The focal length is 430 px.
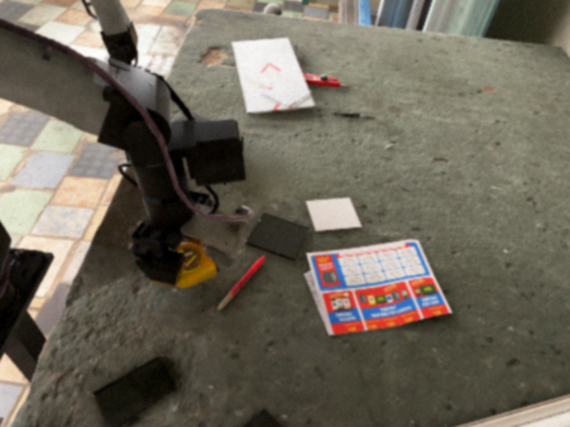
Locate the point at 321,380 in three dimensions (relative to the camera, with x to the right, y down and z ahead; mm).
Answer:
(52, 237, 600)

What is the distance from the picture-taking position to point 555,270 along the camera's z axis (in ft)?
2.58

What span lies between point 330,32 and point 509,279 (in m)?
0.99

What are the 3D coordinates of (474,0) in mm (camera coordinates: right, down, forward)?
(739, -829, 1693)

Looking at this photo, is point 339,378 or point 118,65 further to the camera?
point 339,378

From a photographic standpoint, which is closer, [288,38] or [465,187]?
[465,187]

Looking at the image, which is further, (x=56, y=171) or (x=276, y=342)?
(x=56, y=171)

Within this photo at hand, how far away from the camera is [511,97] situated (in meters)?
1.22

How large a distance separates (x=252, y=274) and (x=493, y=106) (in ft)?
2.87

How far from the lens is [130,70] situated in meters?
0.44

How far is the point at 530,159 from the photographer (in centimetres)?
102.1

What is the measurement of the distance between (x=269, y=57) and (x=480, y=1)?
3.097 ft

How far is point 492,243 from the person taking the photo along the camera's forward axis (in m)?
0.82

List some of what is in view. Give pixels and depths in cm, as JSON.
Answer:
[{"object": "red utility knife", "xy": [317, 78], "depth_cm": 116.5}, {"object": "small block", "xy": [113, 407], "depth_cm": 54.3}, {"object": "large white board", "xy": [250, 56], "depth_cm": 122.4}, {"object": "red writing implement", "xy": [231, 293], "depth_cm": 67.4}, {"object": "printed paper flyer", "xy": [363, 274], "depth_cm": 72.8}]

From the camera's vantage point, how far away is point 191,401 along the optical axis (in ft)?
1.85

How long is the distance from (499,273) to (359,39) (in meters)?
0.92

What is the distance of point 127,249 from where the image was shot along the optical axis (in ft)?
2.38

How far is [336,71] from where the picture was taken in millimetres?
1230
